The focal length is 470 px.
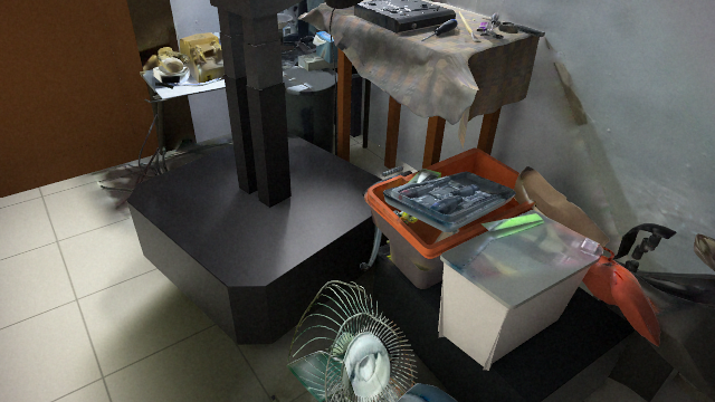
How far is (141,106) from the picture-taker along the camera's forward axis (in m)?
1.89

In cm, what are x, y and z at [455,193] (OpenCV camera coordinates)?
(21.2, -1.6, 103.0)

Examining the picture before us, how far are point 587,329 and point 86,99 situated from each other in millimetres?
1795

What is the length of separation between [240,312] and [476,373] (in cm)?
56.2

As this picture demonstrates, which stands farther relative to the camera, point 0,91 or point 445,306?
point 0,91

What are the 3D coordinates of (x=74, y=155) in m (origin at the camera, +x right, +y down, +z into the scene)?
(-1.091, -0.174, 1.827)

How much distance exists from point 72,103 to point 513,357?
1.70 m

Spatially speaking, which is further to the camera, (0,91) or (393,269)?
(0,91)

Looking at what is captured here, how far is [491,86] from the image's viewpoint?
1291 mm

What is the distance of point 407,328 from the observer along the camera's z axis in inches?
48.99

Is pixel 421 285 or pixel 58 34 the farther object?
pixel 58 34

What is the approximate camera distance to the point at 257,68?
1110 mm

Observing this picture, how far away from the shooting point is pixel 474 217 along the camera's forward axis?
0.97m

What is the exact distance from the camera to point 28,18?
60.33 inches

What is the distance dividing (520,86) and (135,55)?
1.39 meters

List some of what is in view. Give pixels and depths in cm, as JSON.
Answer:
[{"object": "white plastic box", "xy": [503, 300], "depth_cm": 83.1}, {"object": "dark grey tool case", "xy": [444, 202], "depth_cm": 95.0}, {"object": "orange bag", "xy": [598, 280], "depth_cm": 100.6}, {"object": "bright green strip", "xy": [503, 223], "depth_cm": 101.1}]

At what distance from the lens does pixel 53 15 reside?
1.57m

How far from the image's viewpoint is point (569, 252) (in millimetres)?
961
